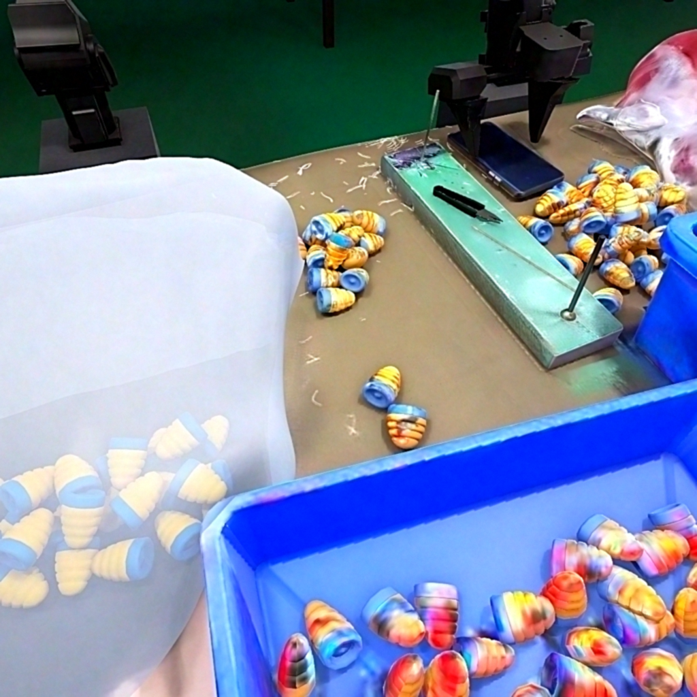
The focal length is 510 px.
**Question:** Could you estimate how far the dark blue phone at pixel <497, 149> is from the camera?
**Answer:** 637 mm

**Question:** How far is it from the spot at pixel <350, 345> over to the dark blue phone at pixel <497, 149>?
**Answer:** 364 mm

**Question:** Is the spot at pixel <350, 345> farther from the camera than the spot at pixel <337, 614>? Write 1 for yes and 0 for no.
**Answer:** 1

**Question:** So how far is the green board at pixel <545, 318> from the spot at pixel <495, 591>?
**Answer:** 232 mm

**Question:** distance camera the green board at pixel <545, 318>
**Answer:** 441 mm

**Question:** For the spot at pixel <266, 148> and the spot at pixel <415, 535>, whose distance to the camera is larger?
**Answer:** the spot at pixel <266, 148>

